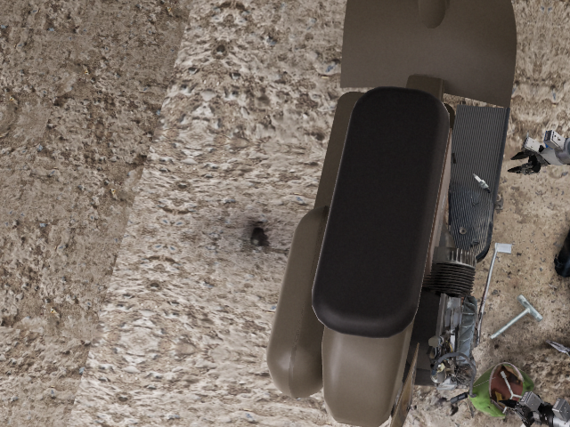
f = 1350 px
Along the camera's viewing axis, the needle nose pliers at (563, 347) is 427 centimetres out.
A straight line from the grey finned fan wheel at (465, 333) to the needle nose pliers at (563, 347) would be 56 centimetres long.
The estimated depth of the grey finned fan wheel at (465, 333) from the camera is 386 centimetres.
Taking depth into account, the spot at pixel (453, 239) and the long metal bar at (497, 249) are 14 centimetres apart.
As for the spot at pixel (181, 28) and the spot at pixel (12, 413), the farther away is the spot at pixel (181, 28).
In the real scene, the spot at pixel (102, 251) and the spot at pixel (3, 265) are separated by 35 centimetres, point to point.
